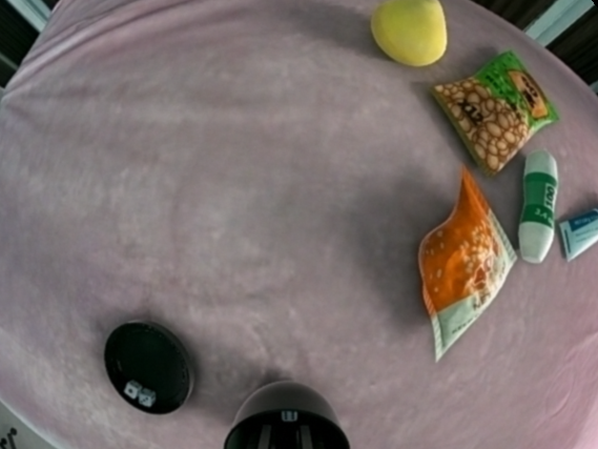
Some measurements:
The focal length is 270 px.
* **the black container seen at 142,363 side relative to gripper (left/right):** left
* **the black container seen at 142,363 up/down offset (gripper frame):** 2.1cm up
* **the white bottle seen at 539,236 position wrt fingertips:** 22.5cm right, 12.8cm up, 3.2cm forward
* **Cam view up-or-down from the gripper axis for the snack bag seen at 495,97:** up
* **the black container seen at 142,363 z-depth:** 19.4cm
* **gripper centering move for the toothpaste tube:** 36.1cm right, 13.9cm up
